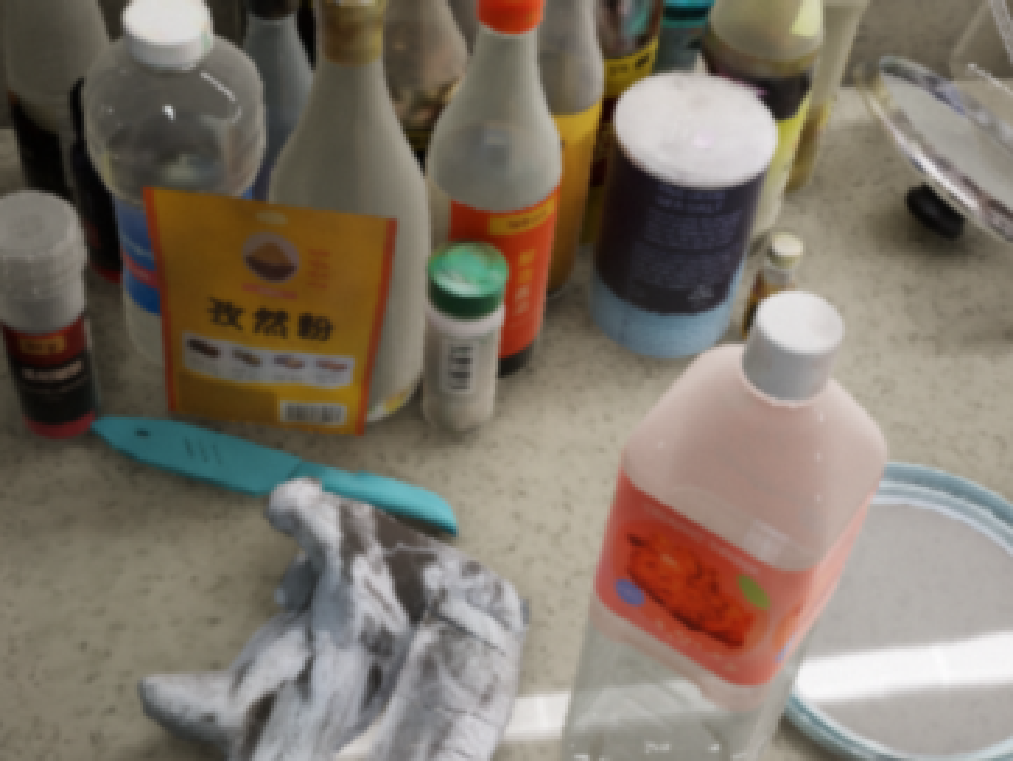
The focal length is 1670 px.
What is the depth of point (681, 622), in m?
0.647
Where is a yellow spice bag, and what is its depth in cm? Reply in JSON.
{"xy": [300, 303], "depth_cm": 81.4}
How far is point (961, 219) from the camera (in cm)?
102.8
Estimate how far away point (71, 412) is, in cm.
85.9
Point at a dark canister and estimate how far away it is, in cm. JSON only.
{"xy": [681, 267], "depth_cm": 90.4}
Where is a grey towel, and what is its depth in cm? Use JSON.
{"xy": [426, 639], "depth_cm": 79.5}
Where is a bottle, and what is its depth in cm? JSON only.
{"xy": [745, 563], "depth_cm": 60.0}
